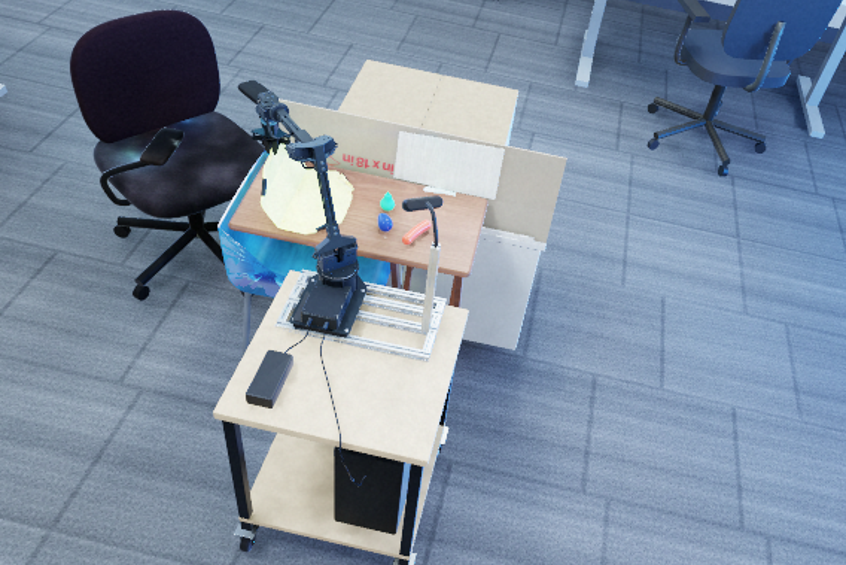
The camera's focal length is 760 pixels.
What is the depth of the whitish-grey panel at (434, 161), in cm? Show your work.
Physical size: about 30.4 cm
Edges: (396, 154), (499, 174)
Size in the image = sqrt((499 - 396)^2 + (174 - 154)^2) = 105 px
Distance from the camera = focal length * physical size / size in the image = 760 * 30.4 / 105 = 220.0 cm
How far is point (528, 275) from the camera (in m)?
2.394
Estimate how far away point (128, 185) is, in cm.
238.4
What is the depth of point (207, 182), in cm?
244.6
